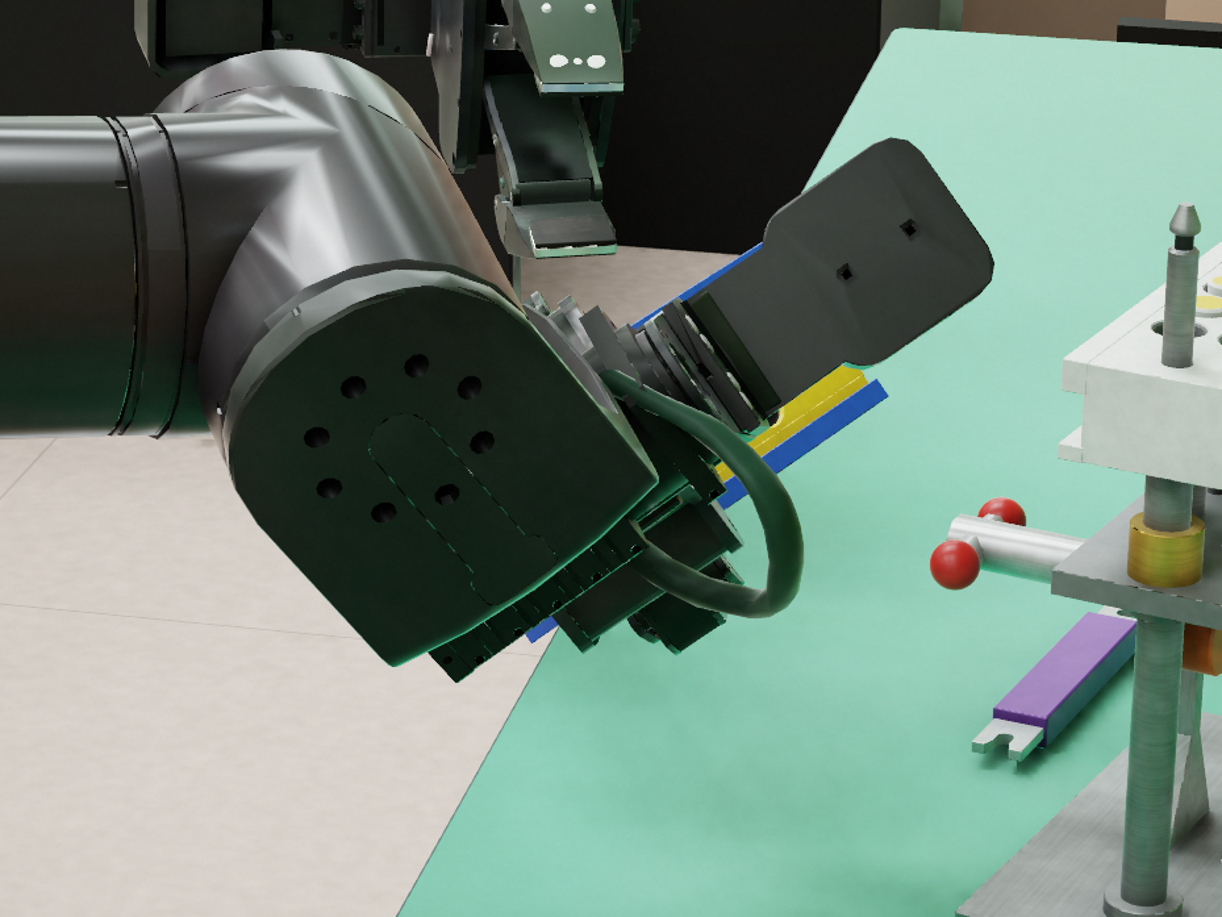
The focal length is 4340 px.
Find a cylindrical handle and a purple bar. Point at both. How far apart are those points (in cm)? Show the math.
Cylindrical handle: at (997, 528), depth: about 136.9 cm
Purple bar: at (1041, 720), depth: about 146.4 cm
Offset in the image plane: about 7.2 cm
Depth offset = 146.4 - 136.9 = 9.5 cm
Total distance = sqrt(offset in the image plane^2 + depth offset^2) = sqrt(7.2^2 + 9.5^2) = 11.9 cm
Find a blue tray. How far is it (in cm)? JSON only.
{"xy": [859, 405], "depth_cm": 134.5}
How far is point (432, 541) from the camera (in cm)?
99.1
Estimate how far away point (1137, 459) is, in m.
1.256
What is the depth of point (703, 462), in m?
1.069
